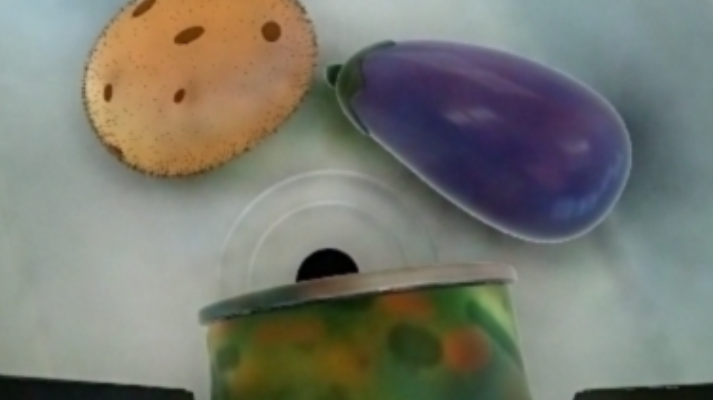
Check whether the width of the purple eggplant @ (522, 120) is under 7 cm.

Yes

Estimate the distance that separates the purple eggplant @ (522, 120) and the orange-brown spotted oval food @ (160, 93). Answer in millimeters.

80 mm

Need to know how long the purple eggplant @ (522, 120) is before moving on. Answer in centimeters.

7 cm

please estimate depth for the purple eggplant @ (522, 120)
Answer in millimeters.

111 mm

